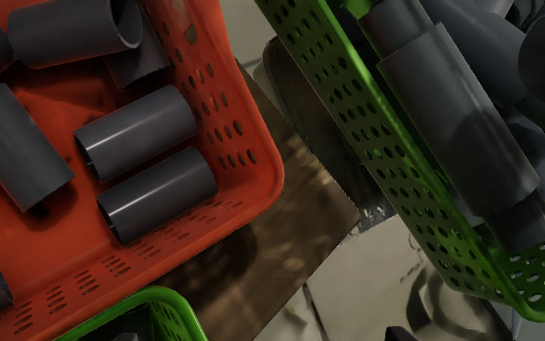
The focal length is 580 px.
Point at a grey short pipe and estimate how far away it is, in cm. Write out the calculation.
Position in the image: (155, 112)
Opposite edges: (84, 159), (189, 106)
Span in the image = sqrt((189 - 84)^2 + (159 - 106)^2) = 118 px
Real span ≈ 6.4 cm
Depth = focal length * real span / span in the image = 580 * 6.4 / 118 = 31.5 cm
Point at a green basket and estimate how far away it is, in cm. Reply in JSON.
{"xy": [396, 156], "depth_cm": 33.4}
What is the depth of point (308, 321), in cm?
59.7
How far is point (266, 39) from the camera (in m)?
0.603
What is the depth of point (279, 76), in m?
0.453
